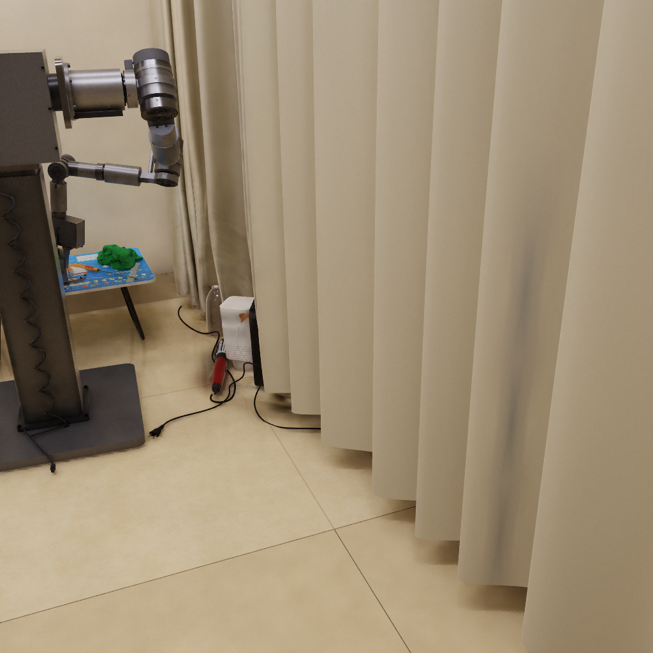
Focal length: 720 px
Query: Tell me how far into the scene the green cloth near (120, 260) sits, measured from the camera. Round it.
Result: Around 2.5 m.
Query: Am I right that the spot at pixel (173, 270) is closer to the camera than the spot at pixel (156, 366), or not? Return a boolean.
Result: False
Query: Work out how far the spot at pixel (173, 270) is from the green cloth near (120, 260). Round it.
Result: About 0.4 m apart.
Query: Please give distance of the spot at pixel (156, 366) from the spot at pixel (301, 493). Round it.
Result: 0.9 m or so.
Query: From where the camera sits, does the spot at pixel (304, 189) lie nearer than the spot at pixel (406, 71)? Return a boolean.
Result: False
Query: distance camera the spot at pixel (301, 493)
Round it.
Result: Its depth is about 1.8 m.
Query: How far are the spot at pixel (106, 550) and the spot at pixel (406, 71) from each other? Round it.
Result: Around 1.2 m.
Query: distance camera the spot at pixel (76, 127)
Round it.
Result: It's roughly 2.6 m from the lens.
